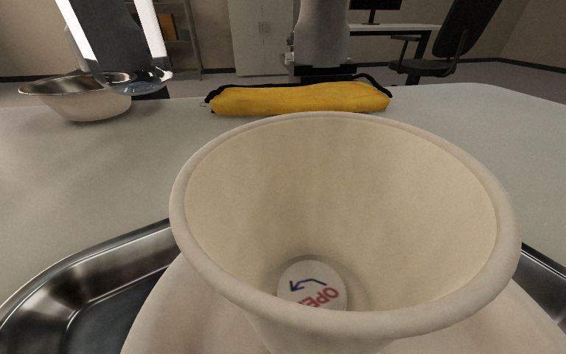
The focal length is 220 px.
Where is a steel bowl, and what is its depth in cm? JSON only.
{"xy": [84, 89], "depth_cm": 35.6}
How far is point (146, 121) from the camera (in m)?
0.317
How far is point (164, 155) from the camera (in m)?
0.241
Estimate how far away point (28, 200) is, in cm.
18.3
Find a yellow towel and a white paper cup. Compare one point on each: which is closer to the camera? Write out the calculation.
Yellow towel: at (281, 102), depth ~ 33.5 cm
White paper cup: at (281, 181), depth ~ 9.5 cm
Comparison: 9.5 < 33.5
Answer: white paper cup
